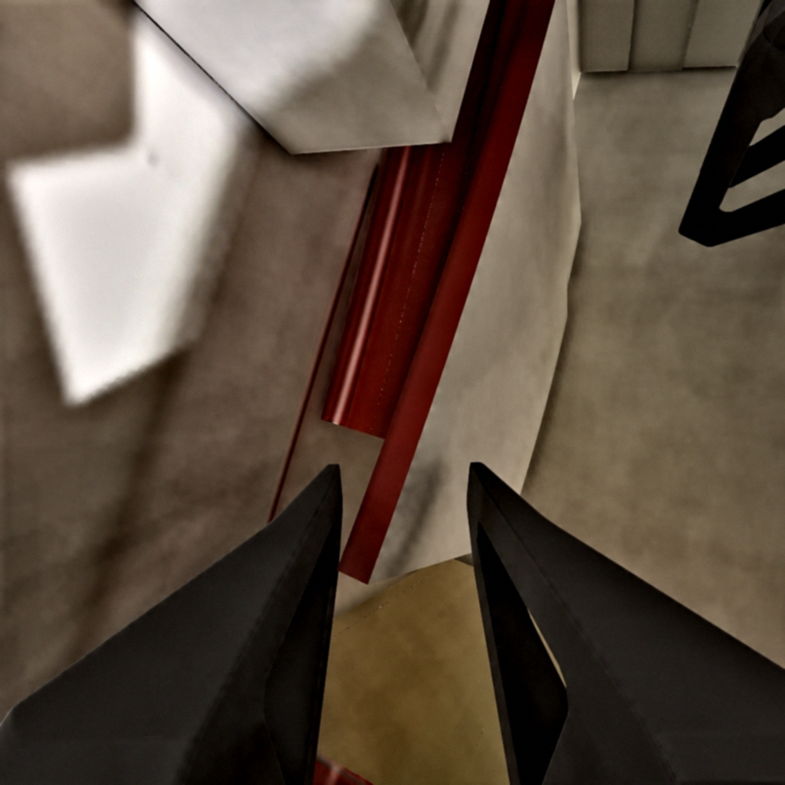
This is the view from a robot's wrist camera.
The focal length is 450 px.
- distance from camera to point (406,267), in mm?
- 131 mm
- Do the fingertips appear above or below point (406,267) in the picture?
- Below
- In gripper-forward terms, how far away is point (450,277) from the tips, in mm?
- 18 mm
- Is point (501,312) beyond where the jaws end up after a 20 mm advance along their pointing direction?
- Yes
